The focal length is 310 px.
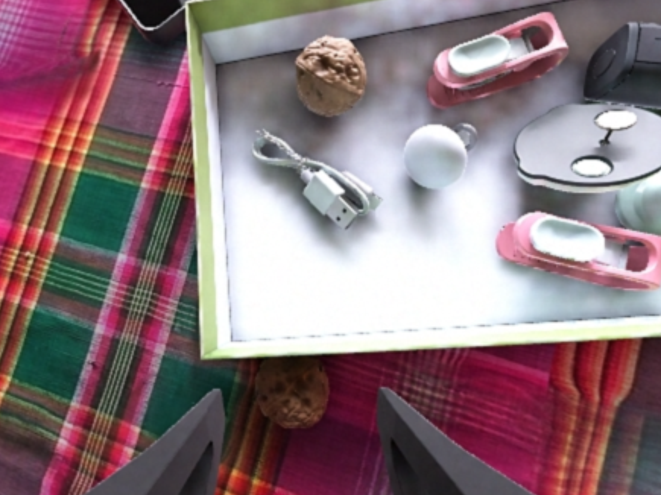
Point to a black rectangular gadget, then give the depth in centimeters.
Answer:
[640,52], 14.3 centimeters

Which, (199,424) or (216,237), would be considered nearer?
(199,424)

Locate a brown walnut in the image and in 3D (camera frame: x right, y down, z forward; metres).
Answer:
(289,383), at (-0.018, 0.053, 0.115)

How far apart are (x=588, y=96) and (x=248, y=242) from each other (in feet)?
0.532

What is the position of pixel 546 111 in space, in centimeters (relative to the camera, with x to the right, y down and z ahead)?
(9.3, -6.1, 16.3)

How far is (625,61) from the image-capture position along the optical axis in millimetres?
144

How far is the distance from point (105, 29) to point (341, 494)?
277mm

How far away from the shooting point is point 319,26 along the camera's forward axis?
0.501ft

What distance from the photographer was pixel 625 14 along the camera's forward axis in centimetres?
17.2

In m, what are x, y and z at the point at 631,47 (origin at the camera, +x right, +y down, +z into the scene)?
(0.110, -0.075, 0.144)

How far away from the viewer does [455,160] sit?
0.131 m

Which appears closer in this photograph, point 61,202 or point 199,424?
point 199,424

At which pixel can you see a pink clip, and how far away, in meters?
(467,82), 0.144 meters

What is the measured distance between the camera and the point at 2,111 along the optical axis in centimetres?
15.4

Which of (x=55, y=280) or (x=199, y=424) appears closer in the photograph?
(x=199, y=424)

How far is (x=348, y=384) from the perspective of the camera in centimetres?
14.0

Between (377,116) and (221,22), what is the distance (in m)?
0.085

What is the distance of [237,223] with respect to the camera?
147 millimetres

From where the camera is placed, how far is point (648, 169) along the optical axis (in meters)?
0.128

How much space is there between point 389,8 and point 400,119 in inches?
1.90
